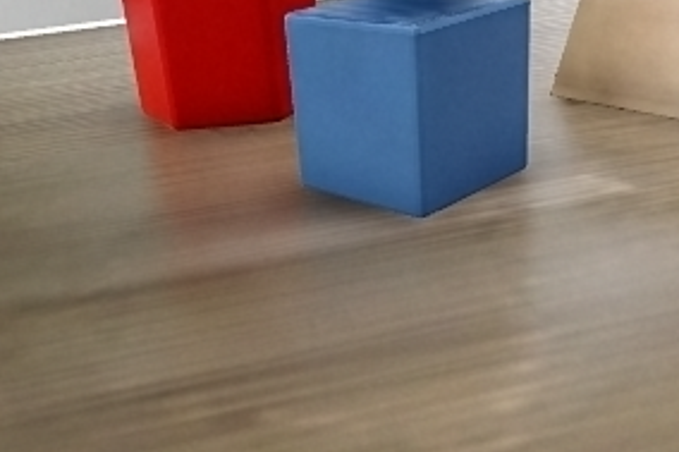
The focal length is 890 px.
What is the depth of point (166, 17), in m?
0.18
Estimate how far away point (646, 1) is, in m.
0.18
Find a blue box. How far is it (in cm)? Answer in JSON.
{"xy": [429, 70], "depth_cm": 13.1}
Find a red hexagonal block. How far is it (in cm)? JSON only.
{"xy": [202, 65], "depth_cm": 18.9}
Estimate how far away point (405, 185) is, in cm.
13.9
